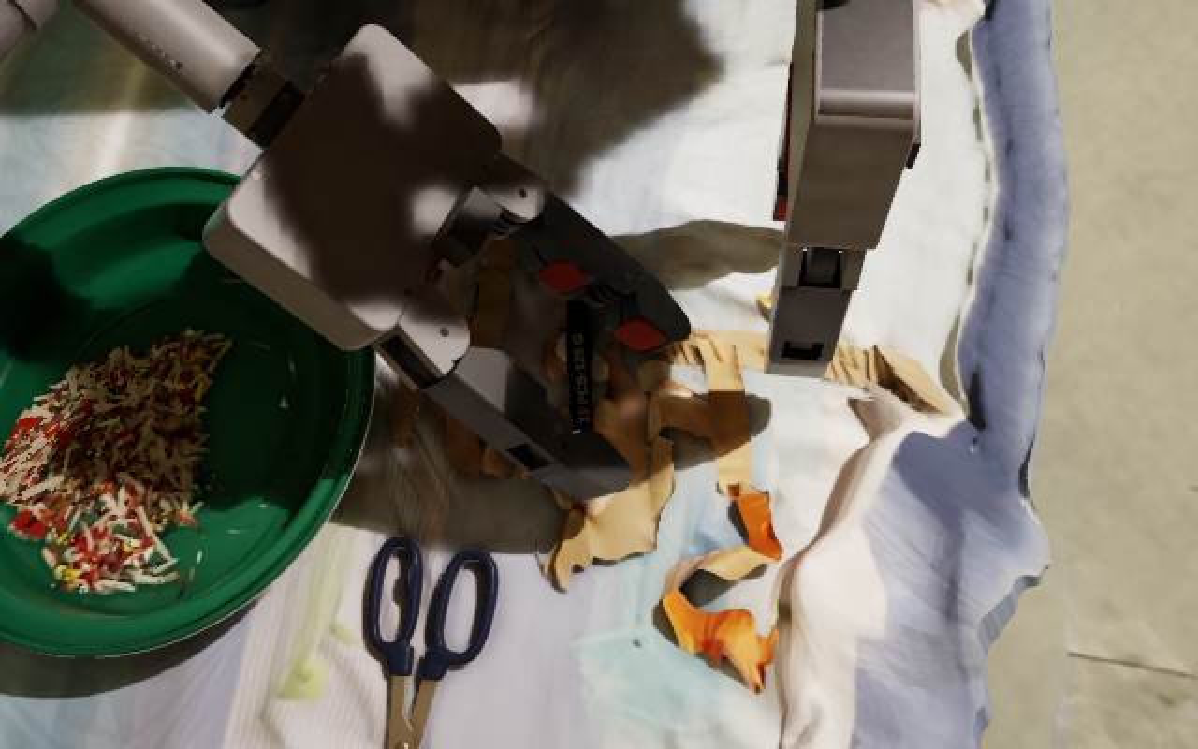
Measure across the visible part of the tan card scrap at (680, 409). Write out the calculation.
Actual size ≈ 4.6 cm
Edges: (646, 411), (709, 409)
Size in the image = √((709 − 646)² + (411 − 409)²) = 63 px
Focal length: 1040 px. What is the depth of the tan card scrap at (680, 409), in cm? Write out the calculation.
Depth = focal length × actual size ÷ size in the image = 1040 × 4.6 ÷ 63 = 75.9 cm
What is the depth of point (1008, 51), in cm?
81.2
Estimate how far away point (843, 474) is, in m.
0.731
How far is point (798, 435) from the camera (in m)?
0.745
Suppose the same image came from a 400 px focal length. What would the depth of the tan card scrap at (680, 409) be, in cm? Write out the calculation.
Depth = focal length × actual size ÷ size in the image = 400 × 4.6 ÷ 63 = 29.2 cm
